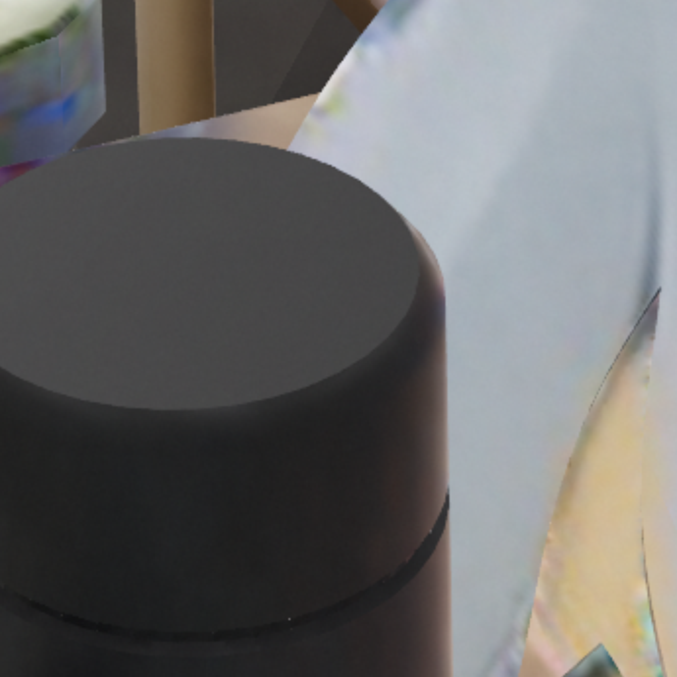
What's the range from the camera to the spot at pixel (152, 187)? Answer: 536 mm.
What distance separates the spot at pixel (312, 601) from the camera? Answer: 518 mm.
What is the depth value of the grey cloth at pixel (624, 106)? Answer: 915 mm.
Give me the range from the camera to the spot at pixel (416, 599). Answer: 533 mm.
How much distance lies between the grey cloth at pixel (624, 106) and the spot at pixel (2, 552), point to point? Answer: 414 mm.
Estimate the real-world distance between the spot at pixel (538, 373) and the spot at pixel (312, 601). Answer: 346 mm.
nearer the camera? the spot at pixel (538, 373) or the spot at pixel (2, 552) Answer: The spot at pixel (2, 552).
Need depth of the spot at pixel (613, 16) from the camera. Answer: 939 mm.
